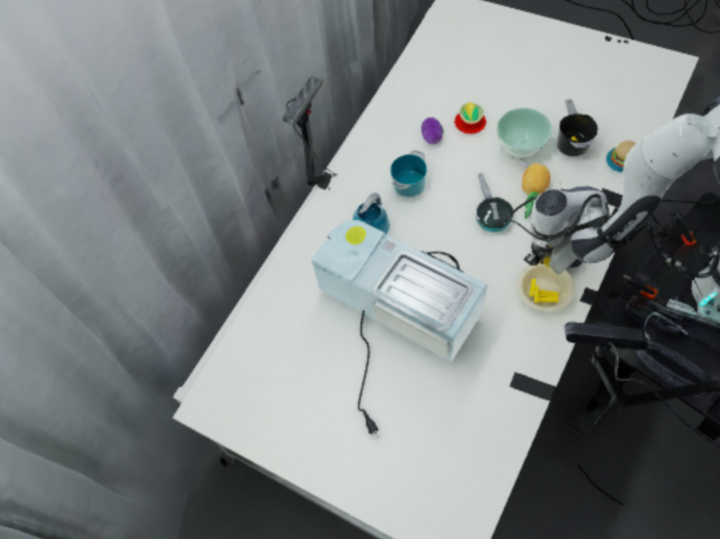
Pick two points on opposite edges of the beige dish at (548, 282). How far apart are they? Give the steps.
True size ~ 16.0 cm
Edges: (517, 280), (574, 295)
Apparent size = sqrt((574 - 517)**2 + (295 - 280)**2) = 59 px
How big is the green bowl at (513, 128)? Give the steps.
True size ~ 17.4 cm
Edges: (501, 142), (548, 118)
Apparent size = sqrt((548 - 501)**2 + (142 - 118)**2) = 53 px
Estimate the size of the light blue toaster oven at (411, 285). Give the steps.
True size ~ 46.8 cm
Edges: (327, 239), (476, 322)
Apparent size = sqrt((476 - 327)**2 + (322 - 239)**2) = 171 px
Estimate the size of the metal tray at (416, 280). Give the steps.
True size ~ 22.7 cm
Edges: (386, 270), (460, 310)
Apparent size = sqrt((460 - 386)**2 + (310 - 270)**2) = 84 px
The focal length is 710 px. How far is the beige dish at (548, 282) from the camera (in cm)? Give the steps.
Distance = focal length * true size / apparent size = 710 * 16.0 / 59 = 192.5 cm
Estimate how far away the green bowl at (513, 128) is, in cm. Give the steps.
Distance = focal length * true size / apparent size = 710 * 17.4 / 53 = 233.1 cm
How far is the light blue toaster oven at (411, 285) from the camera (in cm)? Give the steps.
Distance = focal length * true size / apparent size = 710 * 46.8 / 171 = 194.3 cm
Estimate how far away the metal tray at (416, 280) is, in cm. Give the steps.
Distance = focal length * true size / apparent size = 710 * 22.7 / 84 = 191.9 cm
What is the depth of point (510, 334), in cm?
201.9
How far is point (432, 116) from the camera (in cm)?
240.0
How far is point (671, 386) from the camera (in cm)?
185.5
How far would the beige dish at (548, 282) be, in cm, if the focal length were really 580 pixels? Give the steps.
Distance = focal length * true size / apparent size = 580 * 16.0 / 59 = 157.3 cm
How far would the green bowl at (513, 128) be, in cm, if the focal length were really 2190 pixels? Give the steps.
Distance = focal length * true size / apparent size = 2190 * 17.4 / 53 = 719.0 cm
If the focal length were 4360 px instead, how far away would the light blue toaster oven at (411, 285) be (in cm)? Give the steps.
Distance = focal length * true size / apparent size = 4360 * 46.8 / 171 = 1193.3 cm
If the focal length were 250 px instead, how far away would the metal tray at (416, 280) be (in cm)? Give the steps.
Distance = focal length * true size / apparent size = 250 * 22.7 / 84 = 67.6 cm
